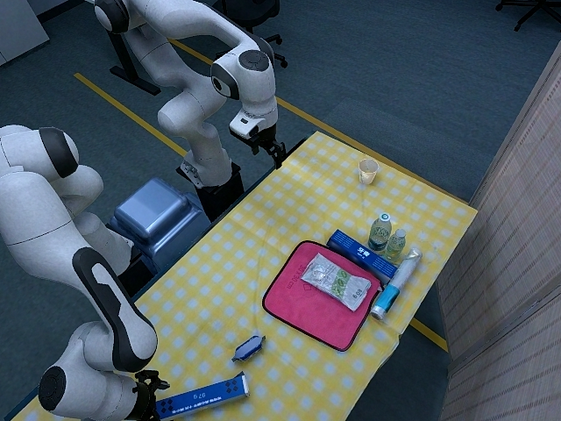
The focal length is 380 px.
How far is the blue cookie pack at [257, 341] from me, looking through this camera (cm)? Answer in JSON. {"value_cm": 107.8}
How far is the blue cookie box at [216, 396] from me, looking through this camera (cm)? Answer in JSON. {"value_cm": 99.2}
How far is the off-white cup at [370, 164] from me, looking through this camera (cm)? Answer in JSON. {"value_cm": 142.5}
How far is the dark blue long box at [382, 270] from me, looking through this camera (cm)? Answer in JSON. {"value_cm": 117.5}
How far is the pinkish-red cloth at [319, 306] from me, looking through this camera (cm)? Answer in JSON. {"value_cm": 116.1}
